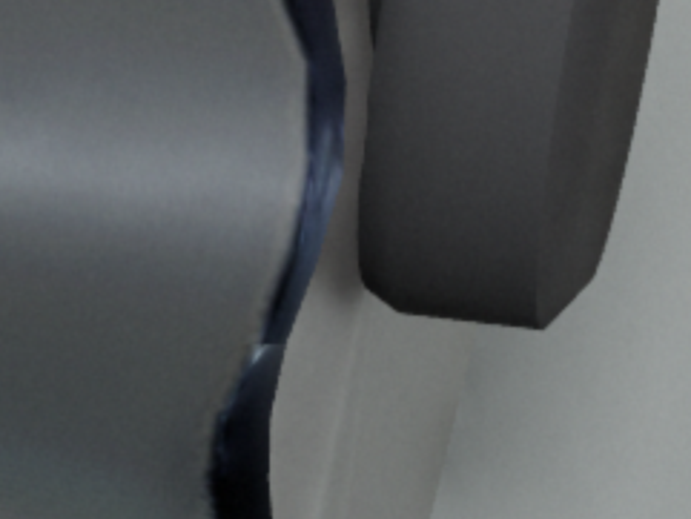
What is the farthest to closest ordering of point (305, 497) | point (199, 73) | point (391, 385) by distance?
point (391, 385) → point (305, 497) → point (199, 73)

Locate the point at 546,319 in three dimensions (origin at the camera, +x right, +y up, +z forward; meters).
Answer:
(0.022, -0.007, 0.597)

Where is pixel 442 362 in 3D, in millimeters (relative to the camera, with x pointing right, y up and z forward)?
(13, -14, 727)

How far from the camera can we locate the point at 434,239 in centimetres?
58.0

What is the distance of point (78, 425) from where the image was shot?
53.8 centimetres

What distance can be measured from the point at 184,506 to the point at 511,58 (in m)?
0.063

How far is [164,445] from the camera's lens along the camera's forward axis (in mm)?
535

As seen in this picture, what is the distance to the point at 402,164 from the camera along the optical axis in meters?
0.574

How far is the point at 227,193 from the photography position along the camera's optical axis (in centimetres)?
52.7

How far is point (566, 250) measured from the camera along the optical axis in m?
0.584

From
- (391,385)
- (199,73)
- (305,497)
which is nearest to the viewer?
(199,73)

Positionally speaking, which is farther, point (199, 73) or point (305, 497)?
point (305, 497)

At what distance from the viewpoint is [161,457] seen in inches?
21.10

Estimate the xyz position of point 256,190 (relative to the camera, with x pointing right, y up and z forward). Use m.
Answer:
(-0.009, 0.007, 0.527)

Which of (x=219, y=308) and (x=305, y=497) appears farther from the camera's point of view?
(x=305, y=497)

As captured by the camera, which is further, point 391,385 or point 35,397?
point 391,385

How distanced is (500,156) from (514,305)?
0.079 feet

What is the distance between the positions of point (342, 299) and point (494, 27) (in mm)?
38

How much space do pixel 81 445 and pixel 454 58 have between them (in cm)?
6.2

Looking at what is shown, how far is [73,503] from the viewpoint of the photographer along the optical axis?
21.46 inches

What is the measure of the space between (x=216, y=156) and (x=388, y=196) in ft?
0.172

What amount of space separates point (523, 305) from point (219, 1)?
7.7cm

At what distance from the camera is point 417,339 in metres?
0.689
